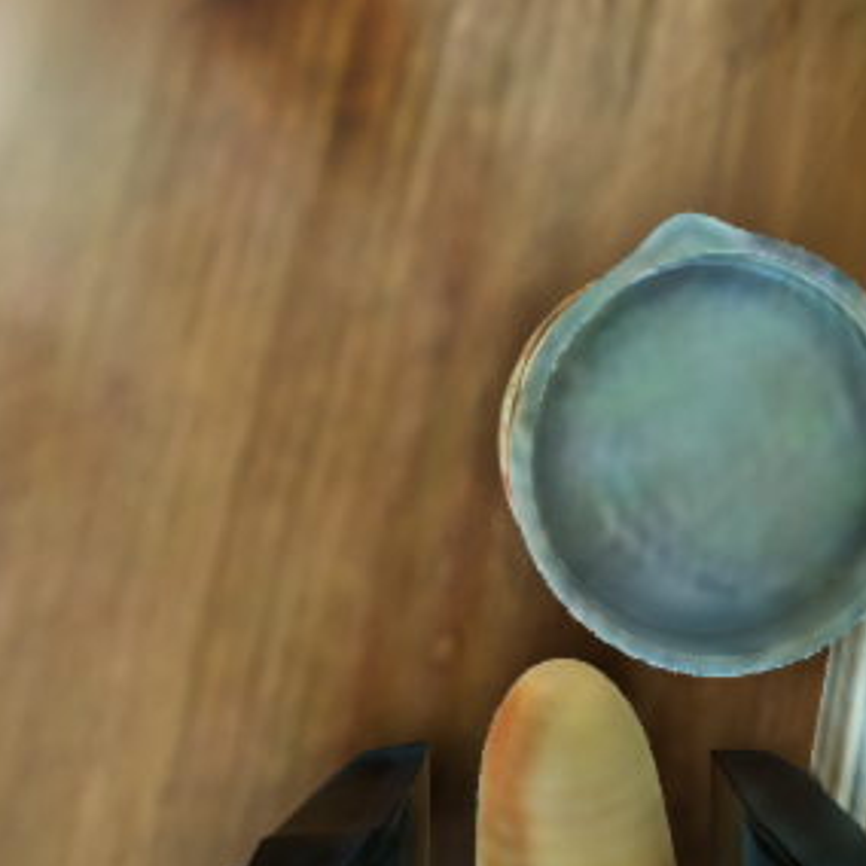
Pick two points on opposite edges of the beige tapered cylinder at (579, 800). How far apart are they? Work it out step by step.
Physical span ~ 2.9 cm
Opposite edges: (479, 800), (663, 800)
Span in pixels = 663 - 479 = 184 px
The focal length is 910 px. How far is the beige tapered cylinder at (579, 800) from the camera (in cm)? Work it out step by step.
Distance from the camera = focal length * physical span / span in pixels = 910 * 2.9 / 184 = 14.3 cm
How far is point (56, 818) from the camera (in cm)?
15.0
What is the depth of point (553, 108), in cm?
16.9
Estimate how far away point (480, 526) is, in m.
0.163
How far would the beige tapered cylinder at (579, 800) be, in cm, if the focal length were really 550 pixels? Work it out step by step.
Distance from the camera = focal length * physical span / span in pixels = 550 * 2.9 / 184 = 8.7 cm
